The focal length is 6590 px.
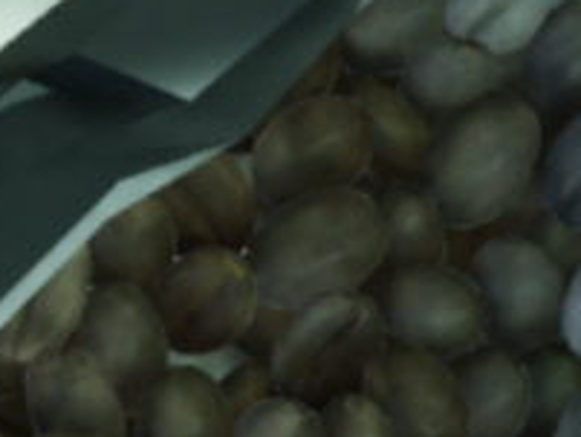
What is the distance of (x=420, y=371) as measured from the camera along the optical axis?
1.707 ft

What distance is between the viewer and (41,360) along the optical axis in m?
0.520

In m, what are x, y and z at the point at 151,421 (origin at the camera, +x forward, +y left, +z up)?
(0.521, 0.011, -0.016)

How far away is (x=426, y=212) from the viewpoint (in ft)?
1.717

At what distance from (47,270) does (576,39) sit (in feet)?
0.577

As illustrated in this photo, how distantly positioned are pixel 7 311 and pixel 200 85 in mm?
16

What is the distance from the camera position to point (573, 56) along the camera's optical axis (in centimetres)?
52.3

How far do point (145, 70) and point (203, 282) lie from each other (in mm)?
170

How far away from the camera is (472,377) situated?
0.521 meters

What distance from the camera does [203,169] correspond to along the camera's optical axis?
52.5 cm

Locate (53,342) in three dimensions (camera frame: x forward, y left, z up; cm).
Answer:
(52.2, 1.9, -1.0)

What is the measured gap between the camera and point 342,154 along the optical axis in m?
0.524

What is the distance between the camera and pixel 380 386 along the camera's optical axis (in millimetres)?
521

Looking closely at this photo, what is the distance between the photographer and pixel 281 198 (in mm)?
527

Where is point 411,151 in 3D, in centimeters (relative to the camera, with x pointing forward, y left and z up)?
(52.6, -1.0, 0.5)
